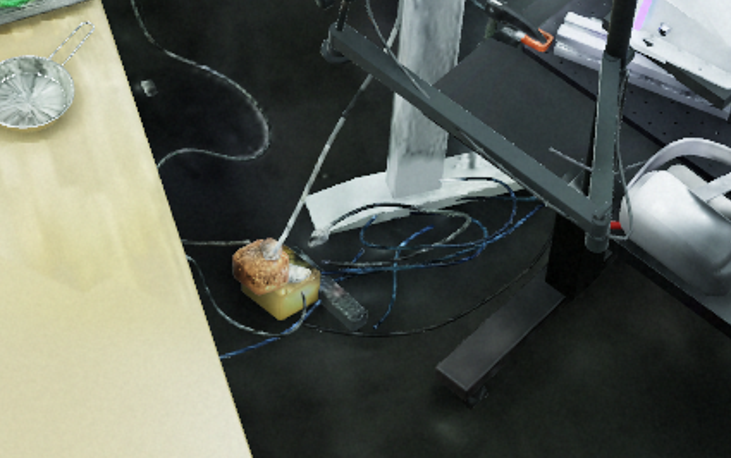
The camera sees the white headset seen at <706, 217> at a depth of 253 centimeters.
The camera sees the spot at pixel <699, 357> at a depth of 339 centimeters.
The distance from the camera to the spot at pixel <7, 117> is 269 centimeters.
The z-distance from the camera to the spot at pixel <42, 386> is 246 centimeters.
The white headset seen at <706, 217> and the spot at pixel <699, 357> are 90 centimeters apart.
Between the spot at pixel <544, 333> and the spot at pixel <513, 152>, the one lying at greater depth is the spot at pixel <544, 333>.
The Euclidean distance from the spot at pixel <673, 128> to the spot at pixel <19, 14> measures 87 centimeters.
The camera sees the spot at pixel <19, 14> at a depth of 278 centimeters.
